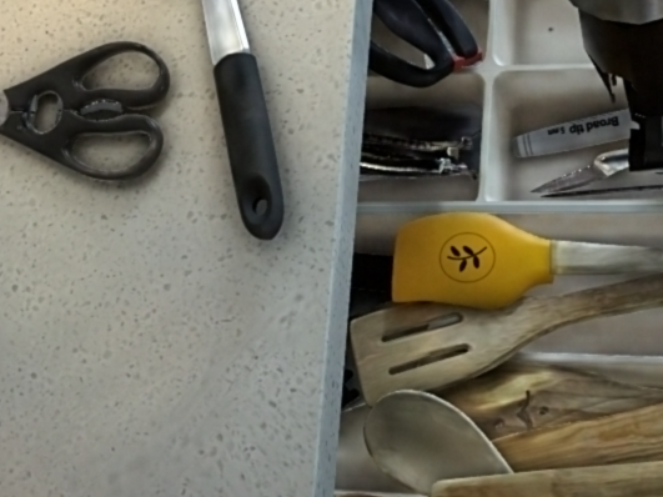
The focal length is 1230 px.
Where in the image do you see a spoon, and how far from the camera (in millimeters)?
(437, 431), 726 millimeters

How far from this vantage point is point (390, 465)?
0.718m

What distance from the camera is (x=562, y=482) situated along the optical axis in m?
0.701

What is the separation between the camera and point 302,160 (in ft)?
2.308

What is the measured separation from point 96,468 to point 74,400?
0.043 m

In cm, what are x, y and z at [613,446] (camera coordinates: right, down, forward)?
(16.5, 11.6, 72.4)

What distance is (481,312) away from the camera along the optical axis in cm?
75.5

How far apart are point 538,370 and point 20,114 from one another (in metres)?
0.352

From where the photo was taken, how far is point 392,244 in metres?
0.838

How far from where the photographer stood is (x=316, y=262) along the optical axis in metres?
0.683

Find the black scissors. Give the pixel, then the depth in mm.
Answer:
[21,127], 757 mm

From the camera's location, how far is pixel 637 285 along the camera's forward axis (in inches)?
29.48

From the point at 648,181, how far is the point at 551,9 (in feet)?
0.472

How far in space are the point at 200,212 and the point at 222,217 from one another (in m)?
0.015

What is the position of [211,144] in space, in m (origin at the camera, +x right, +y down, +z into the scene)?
(-0.070, -0.061, 0.724)

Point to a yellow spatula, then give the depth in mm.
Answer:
(430,259), 765 mm

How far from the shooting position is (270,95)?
72.2 centimetres
